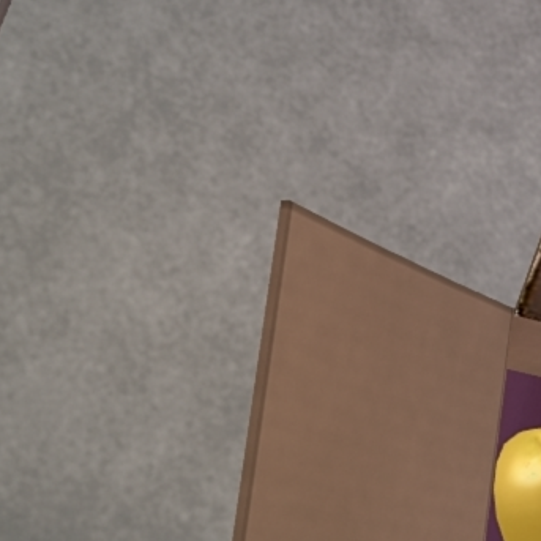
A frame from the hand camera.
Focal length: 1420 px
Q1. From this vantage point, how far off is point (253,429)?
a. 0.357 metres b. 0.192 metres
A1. a. 0.357 metres

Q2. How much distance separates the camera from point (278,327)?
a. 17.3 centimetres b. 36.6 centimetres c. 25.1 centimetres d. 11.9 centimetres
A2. b. 36.6 centimetres

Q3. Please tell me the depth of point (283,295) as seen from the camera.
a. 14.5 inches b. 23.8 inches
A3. a. 14.5 inches

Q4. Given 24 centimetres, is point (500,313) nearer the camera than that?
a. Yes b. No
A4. b. No

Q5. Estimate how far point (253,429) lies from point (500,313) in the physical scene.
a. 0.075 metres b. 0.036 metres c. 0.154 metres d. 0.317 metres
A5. c. 0.154 metres

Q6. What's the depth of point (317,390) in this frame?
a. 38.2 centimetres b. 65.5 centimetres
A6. a. 38.2 centimetres

